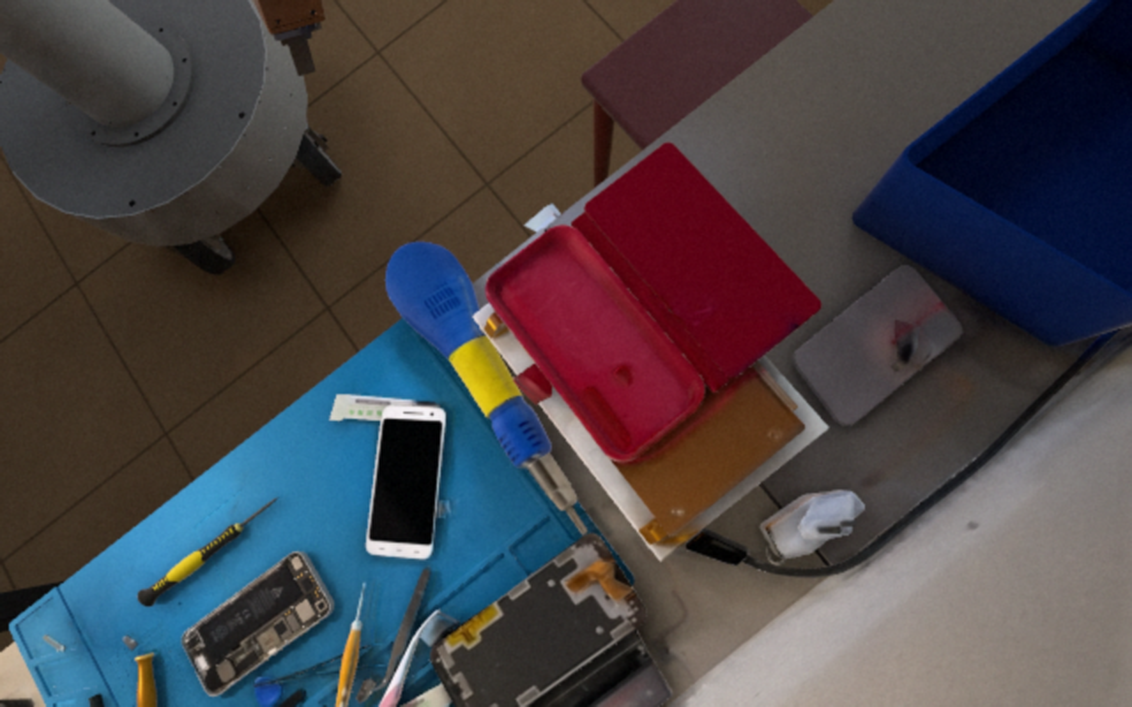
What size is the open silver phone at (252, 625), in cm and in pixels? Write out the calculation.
True span ≈ 12.7 cm
Opposite edges: (194, 668), (320, 576)
Span in pixels = √((320 - 194)² + (668 - 576)²) = 156 px
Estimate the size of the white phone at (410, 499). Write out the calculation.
True span ≈ 12.5 cm
Opposite edges: (404, 558), (422, 406)
Span in pixels = √((422 - 404)² + (558 - 406)²) = 153 px
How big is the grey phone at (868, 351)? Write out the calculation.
True span ≈ 12.7 cm
Opposite edges: (815, 395), (937, 295)
Span in pixels = √((937 - 815)² + (395 - 295)²) = 158 px
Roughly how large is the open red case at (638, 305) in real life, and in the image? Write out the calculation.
True span ≈ 19.7 cm
Opposite edges: (527, 396), (744, 220)
Span in pixels = √((744 - 527)² + (396 - 220)²) = 279 px
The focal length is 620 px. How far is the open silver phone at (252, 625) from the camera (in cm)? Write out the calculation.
Depth = focal length · true span / span in pixels = 620 · 12.7 / 156 = 50.5 cm
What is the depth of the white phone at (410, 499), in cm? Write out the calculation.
Depth = focal length · true span / span in pixels = 620 · 12.5 / 153 = 50.7 cm
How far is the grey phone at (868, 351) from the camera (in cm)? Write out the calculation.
Depth = focal length · true span / span in pixels = 620 · 12.7 / 158 = 49.8 cm
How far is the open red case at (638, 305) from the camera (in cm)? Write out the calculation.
Depth = focal length · true span / span in pixels = 620 · 19.7 / 279 = 43.8 cm
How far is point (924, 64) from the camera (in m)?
0.546
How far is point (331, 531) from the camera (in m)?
0.529
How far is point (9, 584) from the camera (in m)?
1.355
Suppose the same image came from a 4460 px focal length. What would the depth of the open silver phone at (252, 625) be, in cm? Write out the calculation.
Depth = focal length · true span / span in pixels = 4460 · 12.7 / 156 = 363.1 cm
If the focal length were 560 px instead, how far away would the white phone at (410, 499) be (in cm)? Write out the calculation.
Depth = focal length · true span / span in pixels = 560 · 12.5 / 153 = 45.8 cm
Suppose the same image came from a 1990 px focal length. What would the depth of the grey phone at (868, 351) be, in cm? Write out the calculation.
Depth = focal length · true span / span in pixels = 1990 · 12.7 / 158 = 160.0 cm
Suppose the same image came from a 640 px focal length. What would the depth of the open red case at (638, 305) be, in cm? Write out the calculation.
Depth = focal length · true span / span in pixels = 640 · 19.7 / 279 = 45.2 cm
